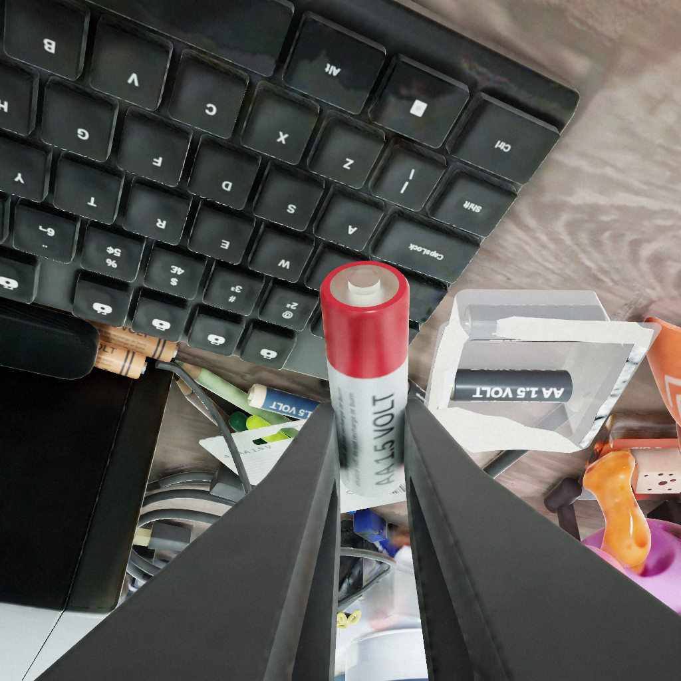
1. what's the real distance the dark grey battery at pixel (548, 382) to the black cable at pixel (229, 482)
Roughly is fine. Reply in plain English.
Roughly 16 centimetres in a straight line.
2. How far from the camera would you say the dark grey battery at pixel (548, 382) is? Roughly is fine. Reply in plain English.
24 centimetres, roughly.
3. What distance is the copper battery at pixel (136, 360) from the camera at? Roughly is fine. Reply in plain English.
Maybe 23 centimetres.
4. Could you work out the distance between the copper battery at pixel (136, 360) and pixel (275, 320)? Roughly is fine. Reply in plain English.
My estimate is 6 centimetres.
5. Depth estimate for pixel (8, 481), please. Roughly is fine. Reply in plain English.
19 centimetres or so.
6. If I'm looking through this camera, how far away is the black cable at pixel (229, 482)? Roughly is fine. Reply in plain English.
Somewhere near 30 centimetres.
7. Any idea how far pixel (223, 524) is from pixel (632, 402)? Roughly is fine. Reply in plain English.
Approximately 26 centimetres.
